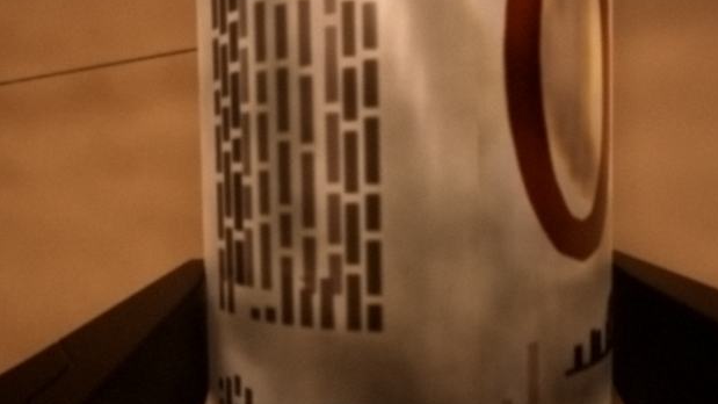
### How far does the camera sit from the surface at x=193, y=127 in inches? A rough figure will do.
Roughly 6 inches

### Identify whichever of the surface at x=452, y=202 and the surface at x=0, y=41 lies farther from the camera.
The surface at x=0, y=41

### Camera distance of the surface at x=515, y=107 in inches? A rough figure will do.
Roughly 3 inches

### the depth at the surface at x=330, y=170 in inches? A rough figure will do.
Roughly 3 inches

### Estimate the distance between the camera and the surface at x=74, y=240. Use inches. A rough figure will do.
Roughly 7 inches

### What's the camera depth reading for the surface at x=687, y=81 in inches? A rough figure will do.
Roughly 5 inches

